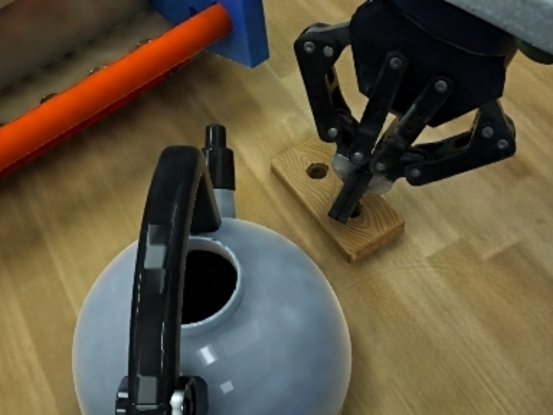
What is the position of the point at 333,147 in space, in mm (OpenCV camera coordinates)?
(36, -38, 472)

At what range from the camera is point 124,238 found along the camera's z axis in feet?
1.502

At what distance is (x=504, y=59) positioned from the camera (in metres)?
0.357

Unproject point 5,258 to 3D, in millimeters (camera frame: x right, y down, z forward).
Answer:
(-165, 31, 457)

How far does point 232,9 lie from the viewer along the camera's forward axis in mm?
464

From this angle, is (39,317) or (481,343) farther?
(39,317)

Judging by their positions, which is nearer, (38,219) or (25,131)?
(25,131)

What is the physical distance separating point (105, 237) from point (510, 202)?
0.807 feet

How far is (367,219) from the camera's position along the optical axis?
0.436m

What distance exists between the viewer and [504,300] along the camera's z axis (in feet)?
1.339

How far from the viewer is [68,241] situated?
46.1 centimetres

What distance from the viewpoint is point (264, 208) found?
1.516ft

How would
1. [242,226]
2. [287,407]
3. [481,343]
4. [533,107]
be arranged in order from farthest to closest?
[533,107] > [481,343] > [242,226] > [287,407]

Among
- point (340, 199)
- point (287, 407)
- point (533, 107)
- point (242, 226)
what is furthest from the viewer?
point (533, 107)

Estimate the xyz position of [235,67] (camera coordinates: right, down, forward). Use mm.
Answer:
(-30, -102, 543)

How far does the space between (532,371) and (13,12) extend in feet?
1.291

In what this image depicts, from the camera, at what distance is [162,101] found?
528mm

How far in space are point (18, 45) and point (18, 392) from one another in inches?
9.67

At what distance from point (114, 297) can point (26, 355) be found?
0.365ft

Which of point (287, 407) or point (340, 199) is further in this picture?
point (340, 199)

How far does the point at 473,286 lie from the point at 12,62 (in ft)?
1.135

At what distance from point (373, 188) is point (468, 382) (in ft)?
0.377

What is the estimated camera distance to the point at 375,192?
417 millimetres
